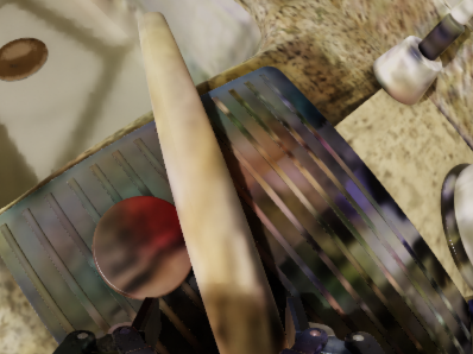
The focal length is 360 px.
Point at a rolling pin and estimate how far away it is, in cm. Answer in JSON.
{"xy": [208, 189], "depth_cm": 20.5}
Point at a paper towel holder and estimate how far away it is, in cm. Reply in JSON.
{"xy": [455, 240], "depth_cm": 31.9}
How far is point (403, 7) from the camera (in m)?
0.35
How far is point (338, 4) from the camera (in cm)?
40.7
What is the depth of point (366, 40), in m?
0.40
